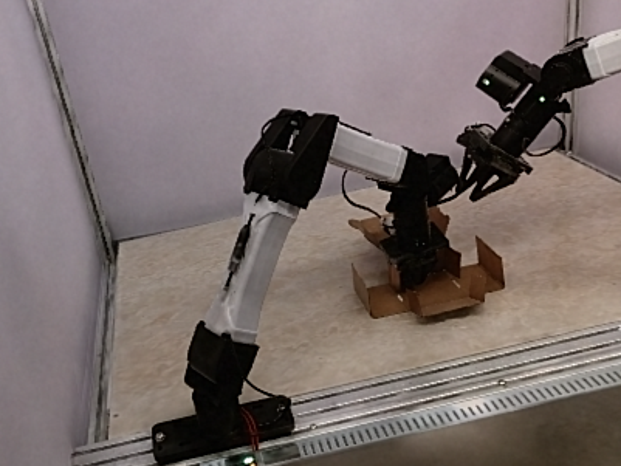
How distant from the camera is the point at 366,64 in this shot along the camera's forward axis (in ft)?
5.16

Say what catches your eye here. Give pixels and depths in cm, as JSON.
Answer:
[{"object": "brown cardboard box", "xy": [380, 296], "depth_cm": 119.1}]

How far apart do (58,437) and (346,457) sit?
0.39 meters

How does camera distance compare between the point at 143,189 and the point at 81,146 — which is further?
the point at 143,189

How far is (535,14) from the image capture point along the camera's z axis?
1.63 meters

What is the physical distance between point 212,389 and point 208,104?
835 mm

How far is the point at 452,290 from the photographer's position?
1183mm

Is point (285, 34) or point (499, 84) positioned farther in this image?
point (285, 34)

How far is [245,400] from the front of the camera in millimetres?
977

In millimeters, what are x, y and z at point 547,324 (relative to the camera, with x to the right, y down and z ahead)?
(364, 143, 1069)

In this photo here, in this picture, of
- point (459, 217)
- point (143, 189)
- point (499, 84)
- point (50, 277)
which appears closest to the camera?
point (50, 277)

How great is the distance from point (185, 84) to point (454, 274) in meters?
0.74

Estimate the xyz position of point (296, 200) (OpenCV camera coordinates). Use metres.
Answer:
(-0.020, -0.042, 0.847)

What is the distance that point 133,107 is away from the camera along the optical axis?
147.5 centimetres

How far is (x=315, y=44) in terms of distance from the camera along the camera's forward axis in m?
1.52

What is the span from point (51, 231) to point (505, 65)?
798 millimetres

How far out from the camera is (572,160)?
1.64 metres

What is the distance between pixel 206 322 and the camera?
34.16 inches
